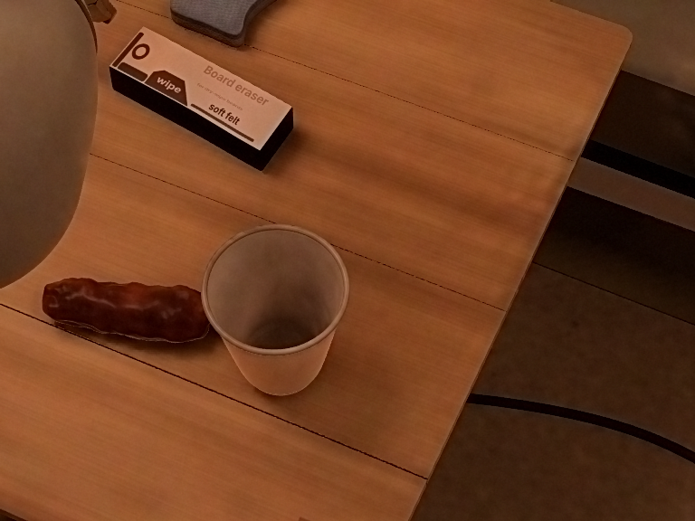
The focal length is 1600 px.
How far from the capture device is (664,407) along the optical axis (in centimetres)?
171.6

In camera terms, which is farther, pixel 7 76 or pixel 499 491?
pixel 499 491

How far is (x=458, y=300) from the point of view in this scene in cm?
126.8

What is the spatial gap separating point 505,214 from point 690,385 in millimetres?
515

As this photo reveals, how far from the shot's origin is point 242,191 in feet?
4.321

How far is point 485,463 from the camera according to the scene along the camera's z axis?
1.684 m

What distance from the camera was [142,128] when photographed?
1.347 m

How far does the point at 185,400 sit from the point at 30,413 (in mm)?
118

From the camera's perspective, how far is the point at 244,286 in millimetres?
1198

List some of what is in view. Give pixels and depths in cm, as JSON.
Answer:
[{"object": "reddish brown bumpy bar", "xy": [75, 307], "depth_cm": 123.3}, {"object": "whitish cup", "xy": [305, 292], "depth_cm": 121.1}]

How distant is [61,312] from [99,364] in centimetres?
5.0

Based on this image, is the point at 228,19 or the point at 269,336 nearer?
the point at 269,336

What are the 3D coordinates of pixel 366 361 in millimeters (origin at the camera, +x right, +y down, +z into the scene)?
(14, 78, 1242)

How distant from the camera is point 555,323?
1765 mm

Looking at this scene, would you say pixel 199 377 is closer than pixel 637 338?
Yes

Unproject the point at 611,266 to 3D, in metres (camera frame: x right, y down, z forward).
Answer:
(0.296, 0.007, 1.796)

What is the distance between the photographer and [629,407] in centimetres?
171.6

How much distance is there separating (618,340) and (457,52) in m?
0.498
